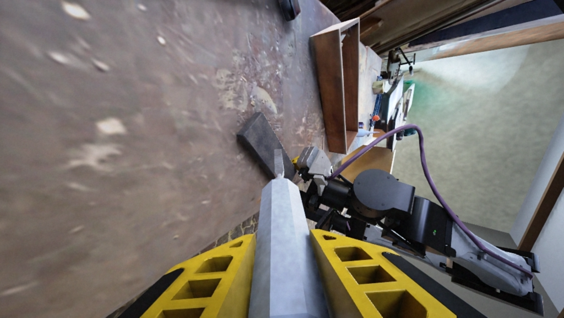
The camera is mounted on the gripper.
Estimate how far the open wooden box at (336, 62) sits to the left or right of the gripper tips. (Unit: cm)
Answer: right by 14.2
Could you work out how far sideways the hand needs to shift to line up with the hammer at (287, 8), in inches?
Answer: right by 0.9
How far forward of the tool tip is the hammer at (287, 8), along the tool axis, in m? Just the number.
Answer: 0.299
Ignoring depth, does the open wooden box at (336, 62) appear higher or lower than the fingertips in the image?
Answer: higher
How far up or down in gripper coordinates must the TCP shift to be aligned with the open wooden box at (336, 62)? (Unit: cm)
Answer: up by 15.4
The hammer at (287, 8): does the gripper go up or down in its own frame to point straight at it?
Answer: up
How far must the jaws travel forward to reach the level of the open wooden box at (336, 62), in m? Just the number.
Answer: 0.358
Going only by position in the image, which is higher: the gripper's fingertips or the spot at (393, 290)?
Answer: the gripper's fingertips
